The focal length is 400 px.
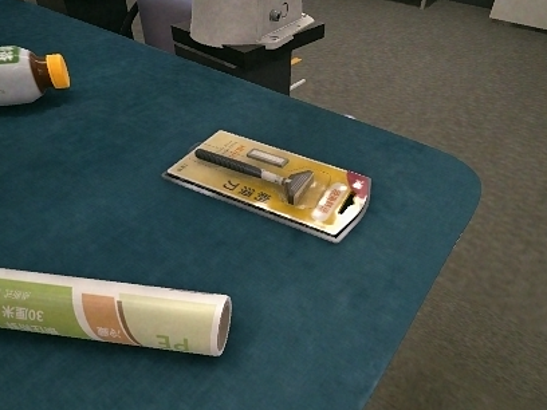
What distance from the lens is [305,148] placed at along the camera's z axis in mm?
450

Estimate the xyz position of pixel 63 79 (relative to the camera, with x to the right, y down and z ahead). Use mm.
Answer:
(-251, -151, 502)

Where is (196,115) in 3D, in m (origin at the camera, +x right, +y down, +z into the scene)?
(-0.093, -0.109, 0.500)

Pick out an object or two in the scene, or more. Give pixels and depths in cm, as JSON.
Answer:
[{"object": "packaged razor", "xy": [309, 200], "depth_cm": 35.4}]

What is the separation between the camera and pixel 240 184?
389mm

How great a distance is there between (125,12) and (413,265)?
94.2 centimetres

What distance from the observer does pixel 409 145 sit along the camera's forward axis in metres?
0.46

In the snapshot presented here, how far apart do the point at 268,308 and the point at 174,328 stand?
0.07 m

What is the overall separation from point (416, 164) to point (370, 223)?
0.11 metres

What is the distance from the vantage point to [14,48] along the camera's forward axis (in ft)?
1.58

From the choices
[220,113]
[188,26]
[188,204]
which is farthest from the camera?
[188,26]

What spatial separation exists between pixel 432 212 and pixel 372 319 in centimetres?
13.9

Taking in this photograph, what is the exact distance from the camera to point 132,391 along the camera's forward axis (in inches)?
9.72

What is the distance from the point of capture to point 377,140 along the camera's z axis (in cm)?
46.5

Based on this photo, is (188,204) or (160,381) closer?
(160,381)

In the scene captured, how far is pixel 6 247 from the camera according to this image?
334 mm

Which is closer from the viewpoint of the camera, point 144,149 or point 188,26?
point 144,149

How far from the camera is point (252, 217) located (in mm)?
363
